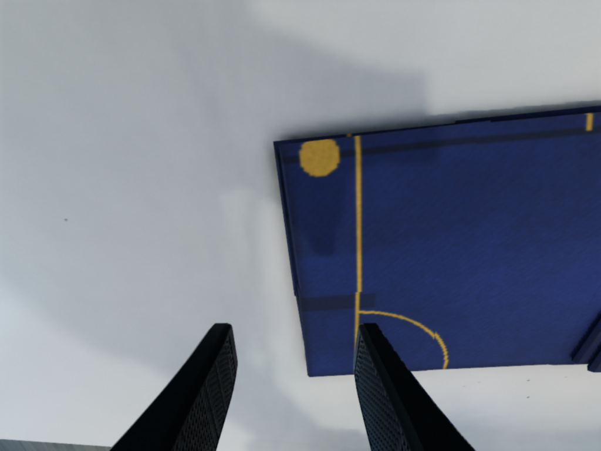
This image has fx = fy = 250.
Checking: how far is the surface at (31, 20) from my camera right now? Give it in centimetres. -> 8.7cm
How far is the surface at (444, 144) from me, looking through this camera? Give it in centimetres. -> 9.7cm
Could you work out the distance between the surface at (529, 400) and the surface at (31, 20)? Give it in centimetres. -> 34.8cm
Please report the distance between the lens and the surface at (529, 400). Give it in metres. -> 0.189m
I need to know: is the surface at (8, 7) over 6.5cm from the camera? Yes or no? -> yes
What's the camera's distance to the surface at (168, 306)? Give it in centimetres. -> 14.6cm
